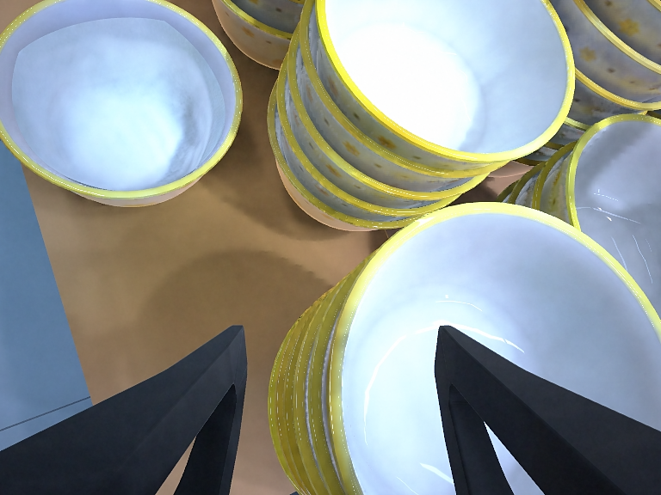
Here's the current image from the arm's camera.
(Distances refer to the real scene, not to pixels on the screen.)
Q1. How far would I have to move to get from point (x=564, y=142) to point (x=423, y=476) in a straight line? No need to be exact.
A1. 21 cm

Q2. Camera distance of point (x=363, y=83)? No need to be exact.
A2. 25 cm

Q3. distance between point (x=363, y=83) and point (x=361, y=425)? No need to be exact.
A3. 17 cm

Q4. From where this photo was taken, how far away is point (x=361, y=425)? No need to be exact.
A4. 18 cm

Q5. What's the as-the-crow-flies distance from point (x=11, y=27) to point (x=352, y=146)? No need to be exact.
A5. 18 cm

